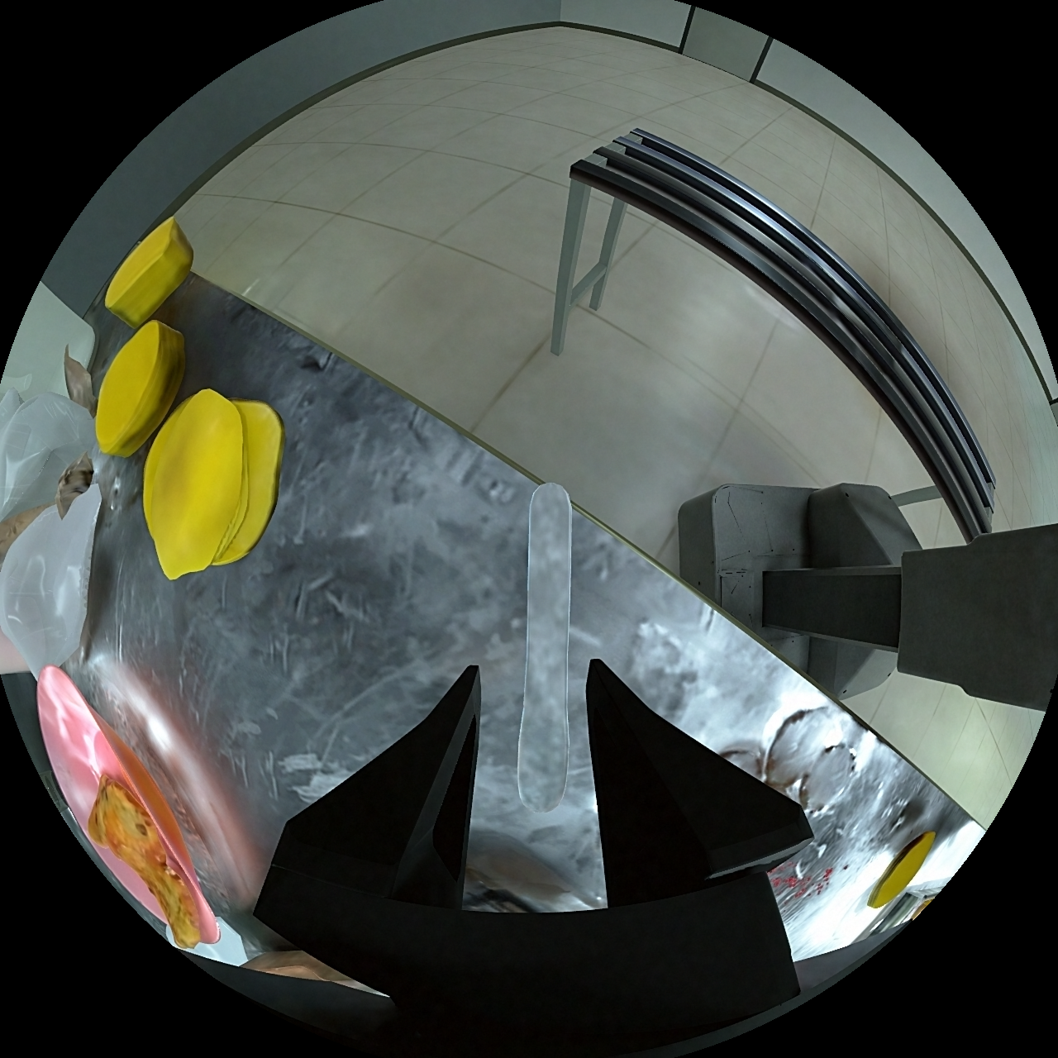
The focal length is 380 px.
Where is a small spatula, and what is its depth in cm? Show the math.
Position in the image: (552, 773)
Opposite edges: (526, 646), (567, 648)
Apparent size = √((567 - 526)² + (648 - 646)²) = 41 px
Actual size ≈ 1.5 cm
Depth = focal length × actual size / apparent size = 380 × 1.5 / 41 = 13.9 cm
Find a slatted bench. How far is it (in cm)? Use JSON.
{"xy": [818, 293], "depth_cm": 40.1}
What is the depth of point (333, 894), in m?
0.027
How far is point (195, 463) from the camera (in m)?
0.128
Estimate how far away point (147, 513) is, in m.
0.135
